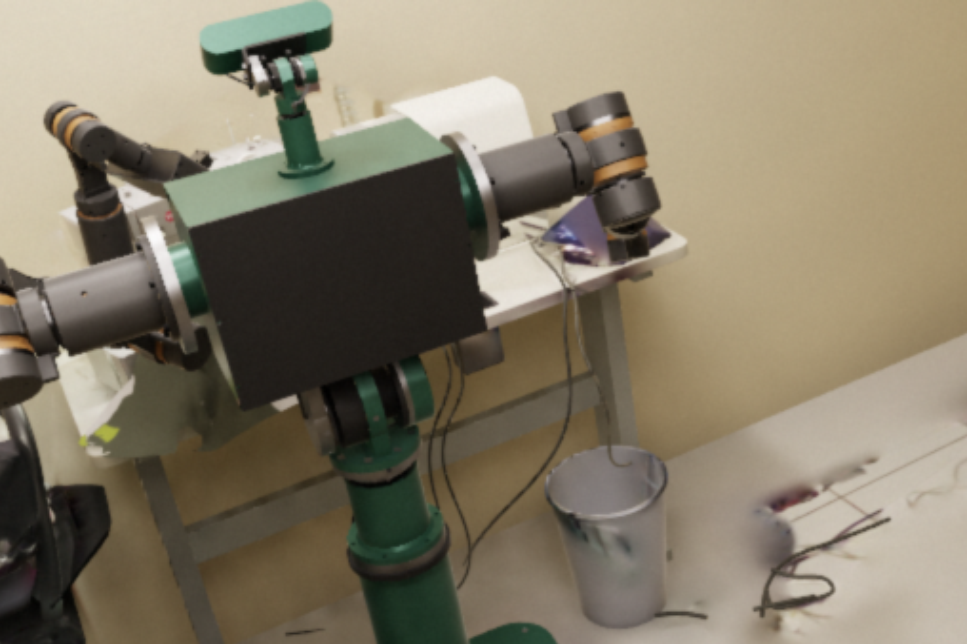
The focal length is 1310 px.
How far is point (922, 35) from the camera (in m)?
2.972
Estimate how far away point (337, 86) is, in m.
2.376
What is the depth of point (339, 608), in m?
2.771
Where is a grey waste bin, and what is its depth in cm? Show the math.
Pixel: (608, 521)
Opposite edges: (562, 537), (665, 537)
Size in the image = 665 - 562 = 103 px
True size: about 20.2 cm
Distance from the camera = focal length * true size / size in the image = 1310 * 20.2 / 103 = 256.9 cm
